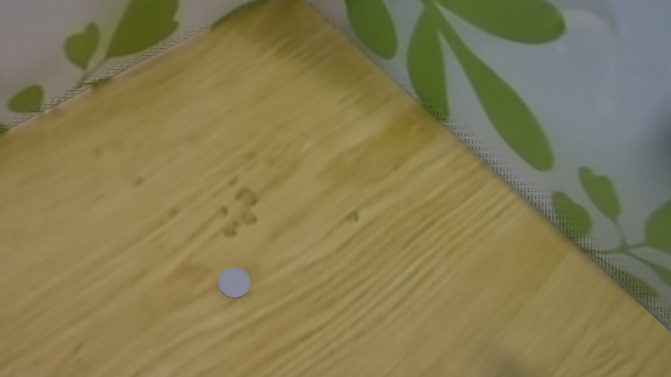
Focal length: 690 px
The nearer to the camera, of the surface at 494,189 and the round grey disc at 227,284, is the round grey disc at 227,284.
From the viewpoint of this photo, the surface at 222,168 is 453 millimetres away.
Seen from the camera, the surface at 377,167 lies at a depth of 480 millimetres.
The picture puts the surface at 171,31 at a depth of 476 millimetres.
